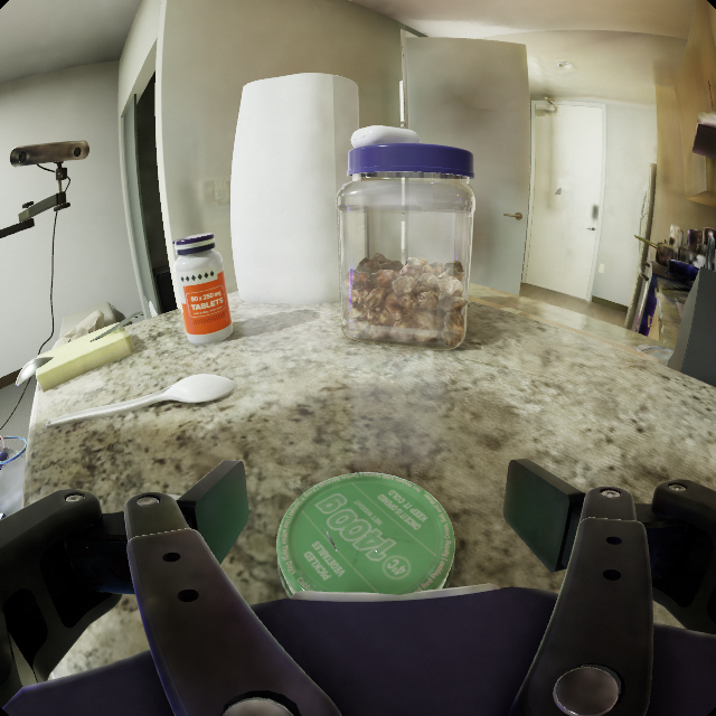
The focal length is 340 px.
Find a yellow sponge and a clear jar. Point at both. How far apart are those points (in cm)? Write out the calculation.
Yellow sponge: at (76, 354), depth ≈ 26.8 cm
Clear jar: at (410, 235), depth ≈ 25.1 cm
Gap in the image plane ≈ 33.7 cm
Depth gap = 26.8 − 25.1 = 1.7 cm
Straight-line distance = √(gap in the image plane² + depth gap²) = √(33.7² + 1.7²) = 33.7 cm
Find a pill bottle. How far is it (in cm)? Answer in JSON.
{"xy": [214, 308], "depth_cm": 30.9}
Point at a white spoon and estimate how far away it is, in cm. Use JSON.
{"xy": [181, 391], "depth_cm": 22.7}
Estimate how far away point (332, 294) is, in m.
0.42
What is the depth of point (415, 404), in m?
0.23
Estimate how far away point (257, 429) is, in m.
0.21
